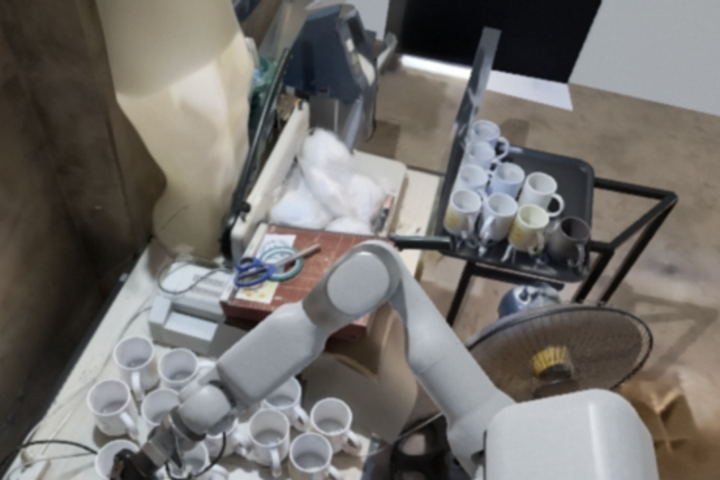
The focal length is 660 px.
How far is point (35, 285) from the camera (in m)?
1.519
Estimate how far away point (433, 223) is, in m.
1.832
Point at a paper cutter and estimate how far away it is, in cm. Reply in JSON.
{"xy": [262, 176], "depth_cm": 161.7}
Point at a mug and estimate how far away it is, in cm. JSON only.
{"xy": [565, 252], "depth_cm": 174.9}
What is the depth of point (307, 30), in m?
1.734
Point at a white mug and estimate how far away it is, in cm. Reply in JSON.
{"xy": [308, 454], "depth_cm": 139.4}
